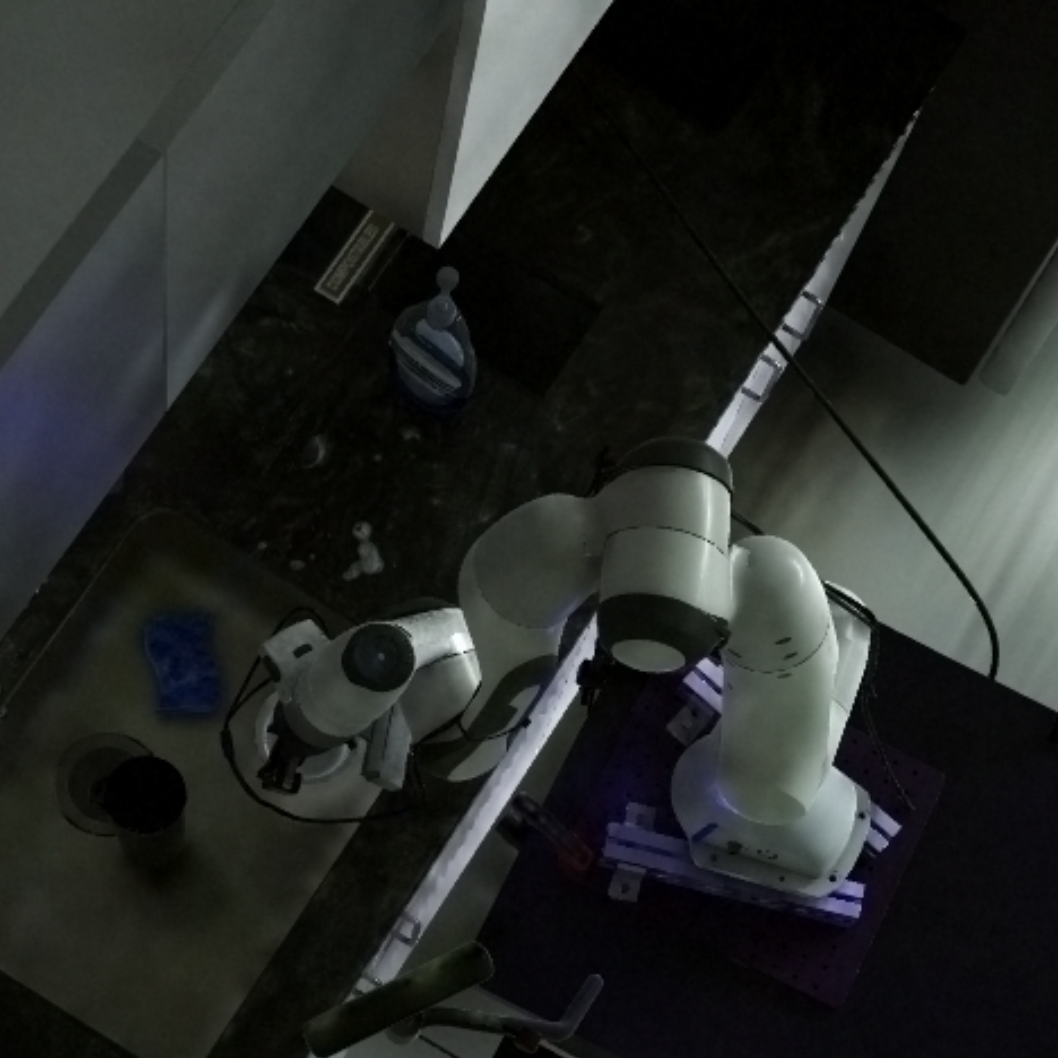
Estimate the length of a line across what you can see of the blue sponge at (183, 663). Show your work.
True size ≈ 11.1 cm
Edges: (180, 614), (186, 712)
Size in pixels = √((186 − 180)² + (712 − 614)²) = 98 px
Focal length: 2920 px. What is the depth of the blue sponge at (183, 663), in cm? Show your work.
Distance = focal length × true size ÷ size in pixels = 2920 × 11.1 ÷ 98 = 330.7 cm
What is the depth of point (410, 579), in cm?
319.5
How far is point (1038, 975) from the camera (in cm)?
327.6
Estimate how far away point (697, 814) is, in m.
3.154
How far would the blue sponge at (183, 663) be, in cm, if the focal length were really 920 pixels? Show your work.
Distance = focal length × true size ÷ size in pixels = 920 × 11.1 ÷ 98 = 104.2 cm
